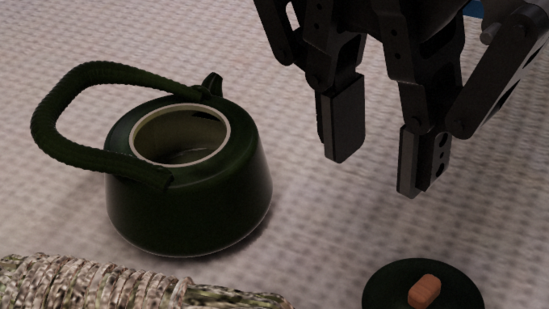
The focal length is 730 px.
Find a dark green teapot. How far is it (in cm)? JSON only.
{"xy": [201, 178], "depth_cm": 38.3}
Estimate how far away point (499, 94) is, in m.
0.25
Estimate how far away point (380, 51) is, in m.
0.56
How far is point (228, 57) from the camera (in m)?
0.56
